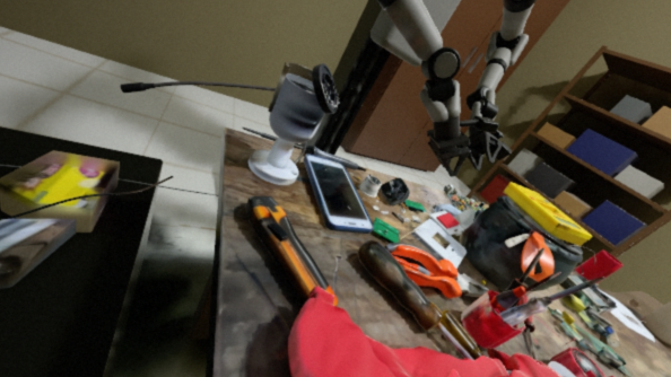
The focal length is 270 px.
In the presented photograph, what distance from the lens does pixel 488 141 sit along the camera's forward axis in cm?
71.5

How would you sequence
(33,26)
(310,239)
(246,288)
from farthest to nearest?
(33,26) > (310,239) > (246,288)

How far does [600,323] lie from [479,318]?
0.40m

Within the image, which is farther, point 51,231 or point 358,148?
point 358,148

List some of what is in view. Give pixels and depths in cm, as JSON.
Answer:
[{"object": "orange pliers", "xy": [446, 278], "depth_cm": 35.1}, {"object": "orange black utility knife", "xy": [273, 238], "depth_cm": 26.7}, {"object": "yellow multimeter", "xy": [524, 201], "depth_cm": 46.4}, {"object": "white switch cover plate", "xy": [428, 229], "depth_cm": 47.1}, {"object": "smartphone", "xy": [337, 189], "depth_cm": 41.7}]

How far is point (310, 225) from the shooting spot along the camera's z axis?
0.34 m

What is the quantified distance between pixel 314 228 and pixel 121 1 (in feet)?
5.71

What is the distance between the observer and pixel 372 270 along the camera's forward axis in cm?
30.9

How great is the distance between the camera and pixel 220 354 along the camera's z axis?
0.19 m

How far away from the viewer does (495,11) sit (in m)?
1.70

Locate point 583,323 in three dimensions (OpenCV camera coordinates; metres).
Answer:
(0.466, 0.254, 0.486)

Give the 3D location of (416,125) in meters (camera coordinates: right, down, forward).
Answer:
(0.640, -0.492, 2.091)

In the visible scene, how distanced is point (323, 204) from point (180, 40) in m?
1.69

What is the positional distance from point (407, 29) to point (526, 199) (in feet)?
1.24

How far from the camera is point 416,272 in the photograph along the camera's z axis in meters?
0.33

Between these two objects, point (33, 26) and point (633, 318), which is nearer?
point (633, 318)

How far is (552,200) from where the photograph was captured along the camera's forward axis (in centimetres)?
205.0

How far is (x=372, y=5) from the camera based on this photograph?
0.81m
